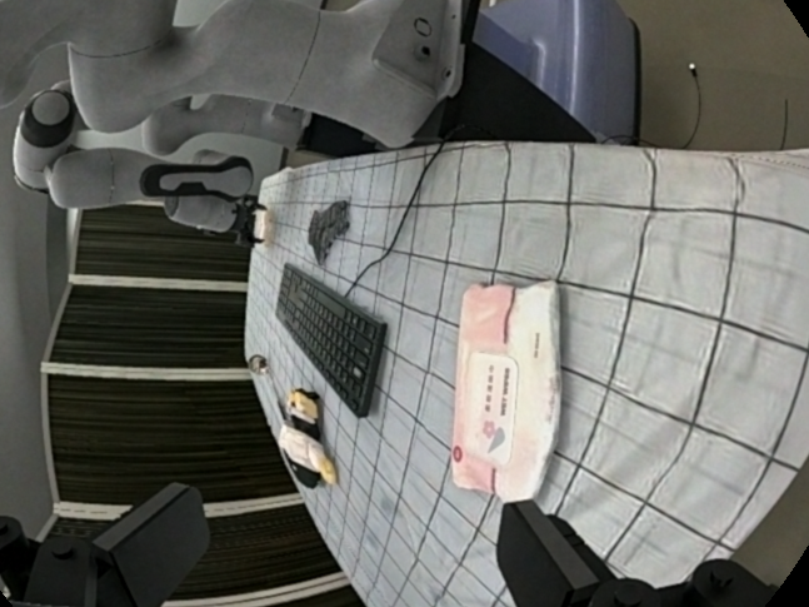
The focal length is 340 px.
How far do I shift left or right to line up with the surface at (679, 289)? Tell me briefly. Answer: 17.3 centimeters to the right.
Report the horizontal and vertical correction that brings the gripper in line with the surface at (759, 194). Answer in a sentence. Answer: Jog 20.5 centimeters to the right and 11.5 centimeters up.
How far in front of the tool tip does the surface at (492, 411) sit along the approach axis, ignoring sideways offset? Tell me briefly. Answer: Estimated 15.7 centimeters.
What advance is still needed to bring the fingertips level with the surface at (759, 194)? Tell me briefly. Answer: Roughly 1.1 centimeters.
Would a move to the left bring the gripper in line with the surface at (492, 411)? Return a boolean. Answer: false
Distance of the surface at (679, 289) from the lens? Answer in a sentence. Answer: That's 13.9 centimeters.
Please tell me how far I should go up or down in the gripper's frame to center on the surface at (679, 289). Tell me briefly. Answer: A correction of 6.8 centimeters up.
